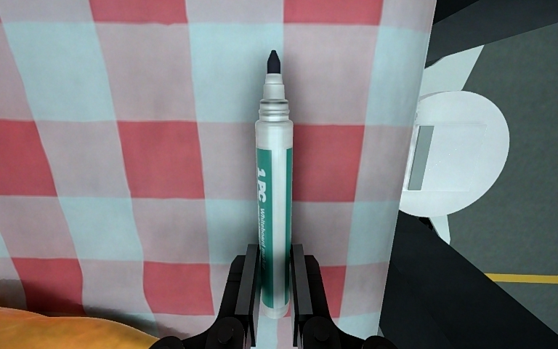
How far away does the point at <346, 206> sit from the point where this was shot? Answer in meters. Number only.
0.117

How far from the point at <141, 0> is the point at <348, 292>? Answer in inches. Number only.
7.2

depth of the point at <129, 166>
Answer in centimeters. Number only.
11.3

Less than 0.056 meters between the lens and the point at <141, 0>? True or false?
False

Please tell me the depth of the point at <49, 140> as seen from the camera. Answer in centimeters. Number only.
11.0

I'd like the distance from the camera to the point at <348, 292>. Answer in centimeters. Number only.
13.5

